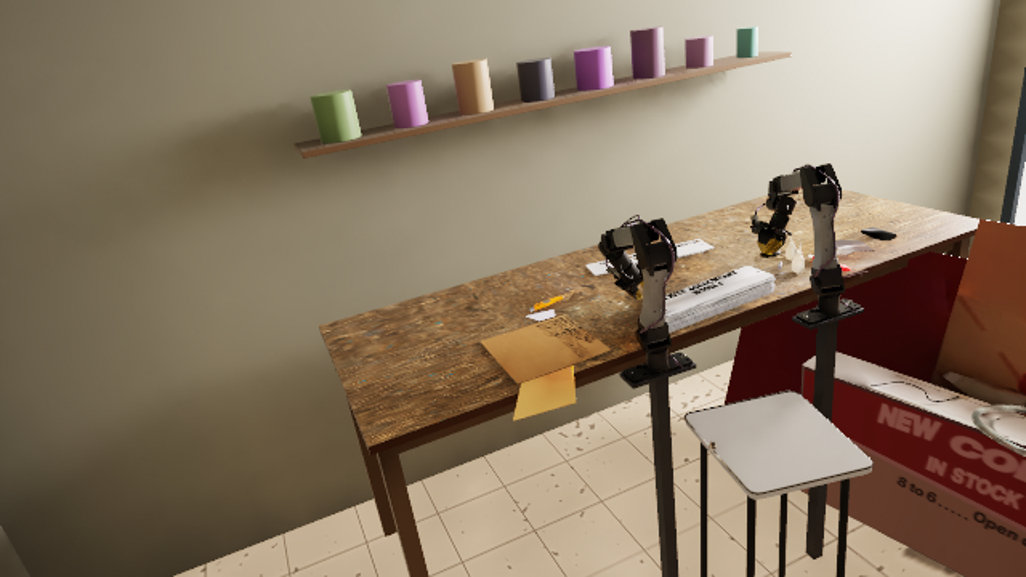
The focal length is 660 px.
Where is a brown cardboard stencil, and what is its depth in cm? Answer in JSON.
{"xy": [571, 343], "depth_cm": 212.8}
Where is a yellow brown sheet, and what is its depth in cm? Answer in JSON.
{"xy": [563, 393], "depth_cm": 187.6}
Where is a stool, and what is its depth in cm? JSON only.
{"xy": [771, 433], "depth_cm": 196.5}
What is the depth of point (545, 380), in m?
1.95
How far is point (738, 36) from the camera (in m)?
2.99
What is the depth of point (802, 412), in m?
2.03
